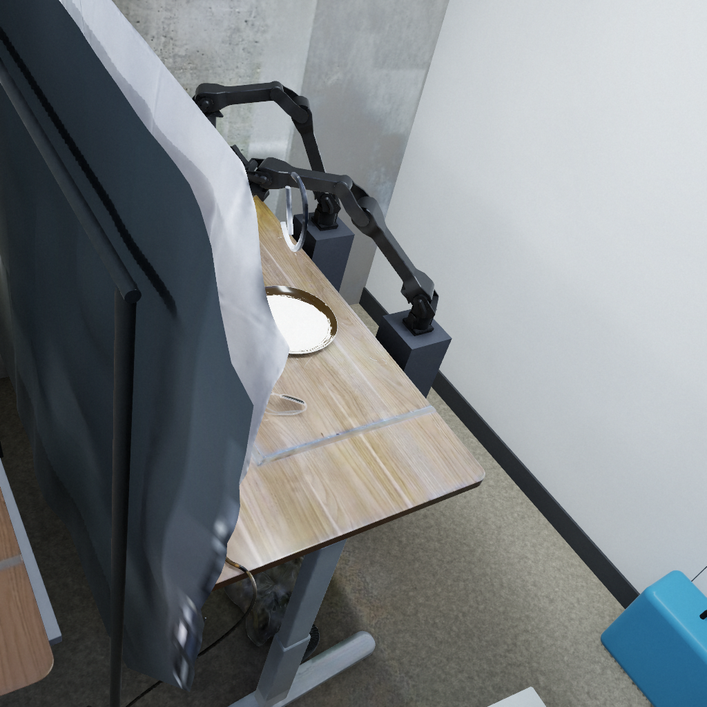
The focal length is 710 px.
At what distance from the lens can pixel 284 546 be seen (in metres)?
1.327

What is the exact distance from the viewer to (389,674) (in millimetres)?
2090

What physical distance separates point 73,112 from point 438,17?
193.9 centimetres

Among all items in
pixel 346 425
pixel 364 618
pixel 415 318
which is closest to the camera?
pixel 346 425

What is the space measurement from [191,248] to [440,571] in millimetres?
1945

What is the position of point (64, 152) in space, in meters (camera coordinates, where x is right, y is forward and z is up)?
(-0.419, 1.029, 0.292)

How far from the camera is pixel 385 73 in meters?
2.572

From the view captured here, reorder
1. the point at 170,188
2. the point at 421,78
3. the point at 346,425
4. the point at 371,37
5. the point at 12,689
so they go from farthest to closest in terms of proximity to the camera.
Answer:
the point at 421,78
the point at 371,37
the point at 346,425
the point at 12,689
the point at 170,188

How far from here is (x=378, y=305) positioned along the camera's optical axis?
3259mm

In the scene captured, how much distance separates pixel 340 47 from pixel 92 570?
1.806m

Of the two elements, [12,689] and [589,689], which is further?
[589,689]

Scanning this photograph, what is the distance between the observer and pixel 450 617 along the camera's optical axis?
7.457 feet

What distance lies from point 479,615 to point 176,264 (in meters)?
1.912

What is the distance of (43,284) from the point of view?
4.194 ft

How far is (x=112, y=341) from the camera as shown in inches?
39.54

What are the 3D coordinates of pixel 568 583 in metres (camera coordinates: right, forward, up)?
(0.751, 2.476, -0.804)

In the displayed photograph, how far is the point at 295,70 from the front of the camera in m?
2.365

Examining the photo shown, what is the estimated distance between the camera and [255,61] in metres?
2.269

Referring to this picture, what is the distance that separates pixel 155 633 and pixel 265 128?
1.768 meters

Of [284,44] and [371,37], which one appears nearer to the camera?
[284,44]

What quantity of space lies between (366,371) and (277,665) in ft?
2.457

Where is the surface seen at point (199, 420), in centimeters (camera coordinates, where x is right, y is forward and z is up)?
(-16.9, 77.9, -7.4)
